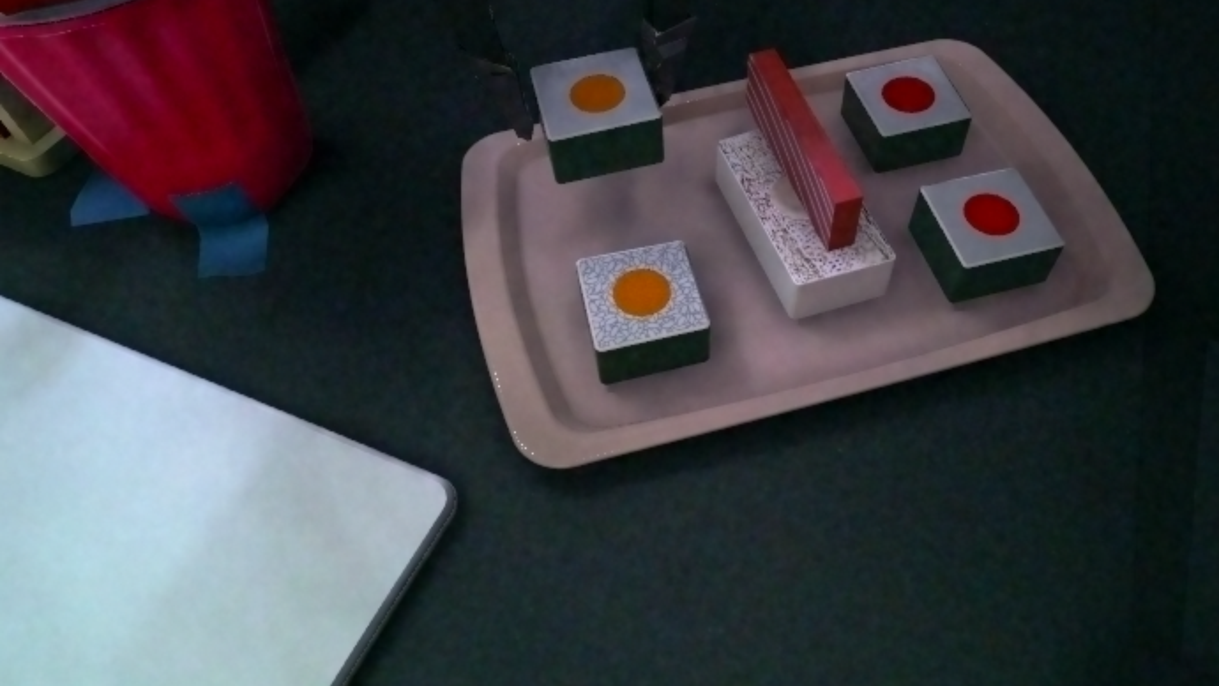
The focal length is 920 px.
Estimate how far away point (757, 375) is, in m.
0.301
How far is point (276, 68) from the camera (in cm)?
31.5
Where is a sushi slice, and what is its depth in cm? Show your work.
Location: (923, 103)
Opposite edges: (848, 126), (964, 101)
Apparent size = sqrt((964 - 848)^2 + (126 - 101)^2) = 119 px
True size: about 4.4 cm
Distance from the camera = focal length * true size / apparent size = 920 * 4.4 / 119 = 34.0 cm
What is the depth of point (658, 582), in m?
0.264
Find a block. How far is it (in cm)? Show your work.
Location: (633, 335)
Opposite edges: (631, 249), (659, 373)
Apparent size = sqrt((659 - 631)^2 + (373 - 249)^2) = 127 px
True size: about 4.1 cm
Distance from the camera = focal length * true size / apparent size = 920 * 4.1 / 127 = 29.7 cm
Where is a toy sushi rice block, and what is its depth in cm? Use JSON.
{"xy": [824, 276], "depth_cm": 29.7}
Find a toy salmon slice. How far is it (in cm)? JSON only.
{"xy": [820, 193], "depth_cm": 29.4}
